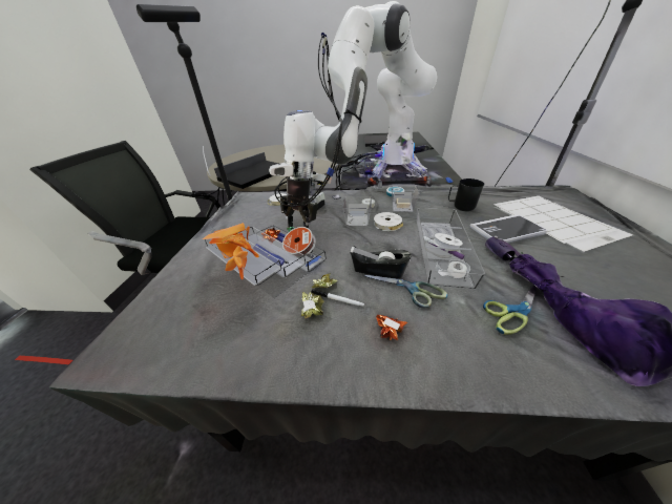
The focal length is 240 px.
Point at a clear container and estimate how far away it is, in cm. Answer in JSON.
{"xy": [354, 213], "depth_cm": 83.4}
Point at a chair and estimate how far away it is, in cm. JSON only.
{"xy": [125, 212], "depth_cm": 126.3}
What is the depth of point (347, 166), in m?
1.367
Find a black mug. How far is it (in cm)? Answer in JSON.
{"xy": [469, 189], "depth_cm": 85.4}
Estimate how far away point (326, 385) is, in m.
0.438
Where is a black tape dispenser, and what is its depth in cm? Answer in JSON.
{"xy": [390, 271], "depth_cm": 63.0}
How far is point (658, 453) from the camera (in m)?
0.492
